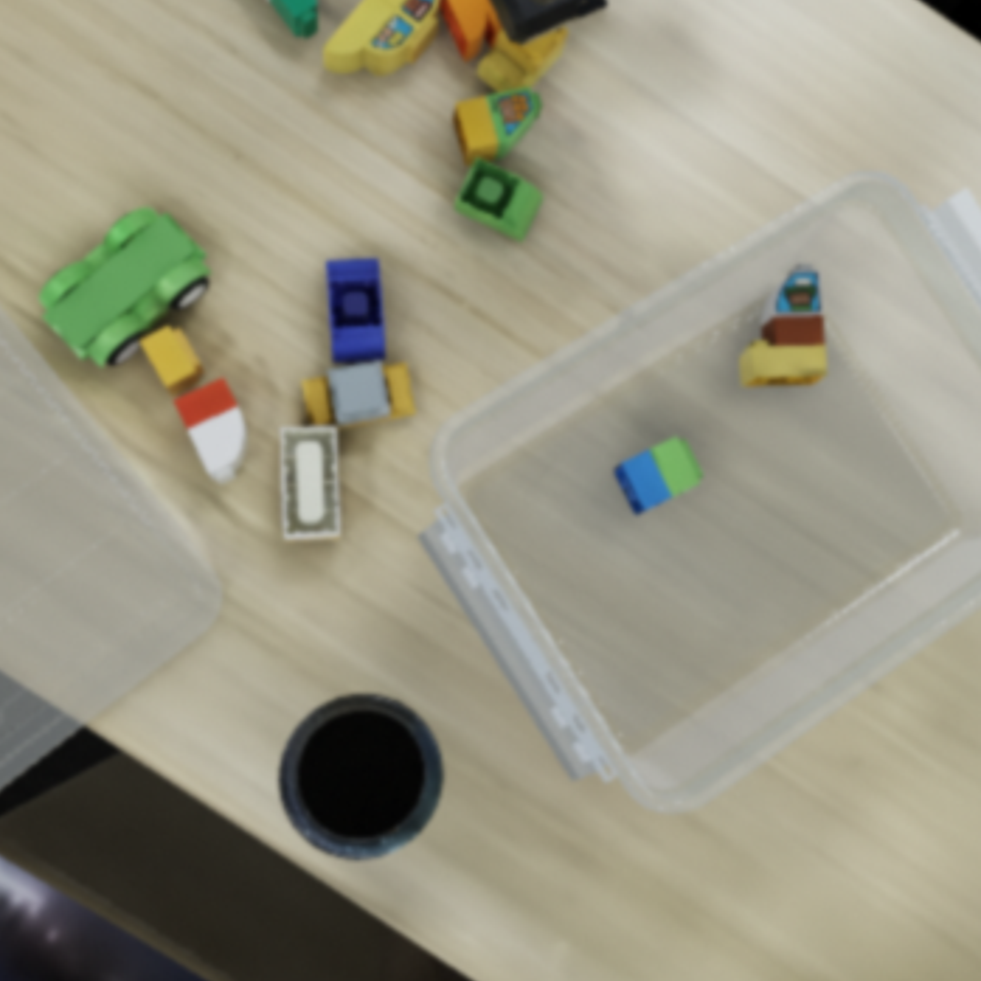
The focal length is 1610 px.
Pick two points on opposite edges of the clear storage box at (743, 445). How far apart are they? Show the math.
Real span ≈ 24.0 cm
Edge pixels: (645, 298), (892, 668)
Apparent span = √((892 - 645)² + (668 - 298)²) = 445 px
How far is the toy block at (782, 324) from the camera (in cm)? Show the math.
Real span ≈ 6.8 cm
Edge pixels: (782, 281), (782, 385)
Apparent span = 385 - 281 = 104 px
Distance from the camera = focal length × real span / apparent span = 1610 × 6.8 / 104 = 105.3 cm
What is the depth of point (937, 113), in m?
1.077
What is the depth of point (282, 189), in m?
0.997
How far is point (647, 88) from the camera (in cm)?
104.7
